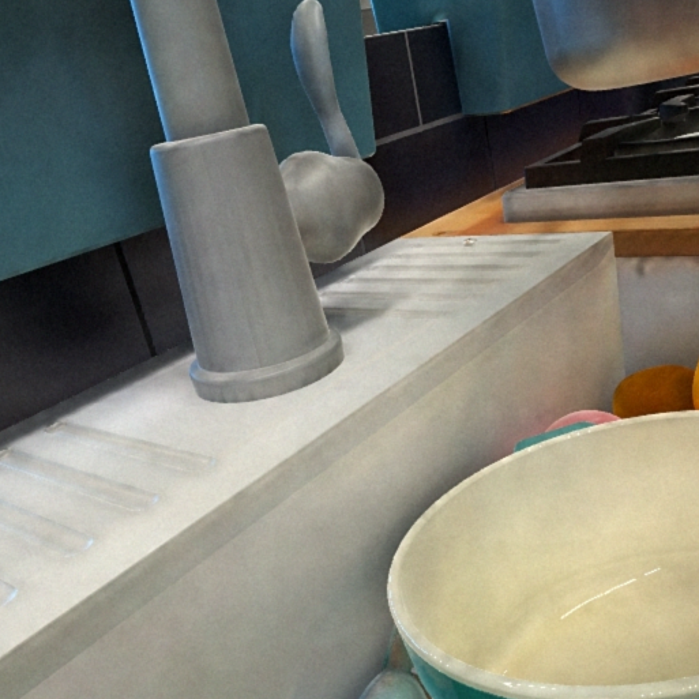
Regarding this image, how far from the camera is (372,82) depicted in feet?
1.241

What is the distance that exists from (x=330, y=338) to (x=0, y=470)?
0.104 metres

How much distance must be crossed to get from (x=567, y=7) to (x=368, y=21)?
1682mm

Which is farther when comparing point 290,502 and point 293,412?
point 293,412

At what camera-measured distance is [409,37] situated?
0.398 m

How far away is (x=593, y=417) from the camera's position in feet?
0.883

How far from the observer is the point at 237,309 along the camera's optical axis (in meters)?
0.224

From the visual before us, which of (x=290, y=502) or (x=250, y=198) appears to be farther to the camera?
(x=250, y=198)

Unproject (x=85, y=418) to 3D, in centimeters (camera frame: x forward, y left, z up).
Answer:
(24.5, 8.4, -2.2)

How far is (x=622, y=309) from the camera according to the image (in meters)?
0.339

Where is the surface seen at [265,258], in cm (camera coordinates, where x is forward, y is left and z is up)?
(22.2, 2.4, 2.6)

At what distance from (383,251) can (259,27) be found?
5.25 inches

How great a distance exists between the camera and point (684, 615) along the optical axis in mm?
226

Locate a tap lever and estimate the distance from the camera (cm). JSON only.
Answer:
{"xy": [331, 121], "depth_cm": 26.2}

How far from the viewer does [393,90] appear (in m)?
0.391

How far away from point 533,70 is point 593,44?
0.800 ft

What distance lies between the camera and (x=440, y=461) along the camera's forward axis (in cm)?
24.0

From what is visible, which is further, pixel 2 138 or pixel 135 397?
pixel 135 397
